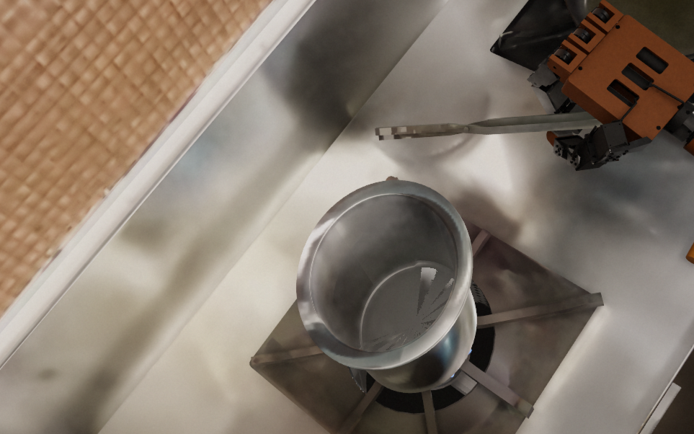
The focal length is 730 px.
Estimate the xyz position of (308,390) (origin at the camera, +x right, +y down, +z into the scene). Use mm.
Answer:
(-56, 248, 1048)

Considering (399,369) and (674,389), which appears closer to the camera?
(399,369)

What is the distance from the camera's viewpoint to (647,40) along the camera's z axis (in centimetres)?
89.2

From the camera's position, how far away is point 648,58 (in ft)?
2.93

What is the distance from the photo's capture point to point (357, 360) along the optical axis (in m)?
0.81

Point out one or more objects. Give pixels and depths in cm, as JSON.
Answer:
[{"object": "steel pot", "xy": [406, 276], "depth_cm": 105.3}]

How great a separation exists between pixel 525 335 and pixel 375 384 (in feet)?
0.71

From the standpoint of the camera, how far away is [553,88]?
969mm

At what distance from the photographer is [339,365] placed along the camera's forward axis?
1051 mm

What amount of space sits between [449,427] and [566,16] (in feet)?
2.25

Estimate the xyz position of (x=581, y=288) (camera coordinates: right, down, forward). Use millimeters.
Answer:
(322, 99, 1009)

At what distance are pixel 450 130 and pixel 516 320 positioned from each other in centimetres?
28.6

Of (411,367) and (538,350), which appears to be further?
(538,350)

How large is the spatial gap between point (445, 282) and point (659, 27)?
20.24 inches

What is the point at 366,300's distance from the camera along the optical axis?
1049 mm

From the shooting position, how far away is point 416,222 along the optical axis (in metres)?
0.93

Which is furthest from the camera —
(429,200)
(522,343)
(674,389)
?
(674,389)

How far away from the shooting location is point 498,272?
1.05 meters
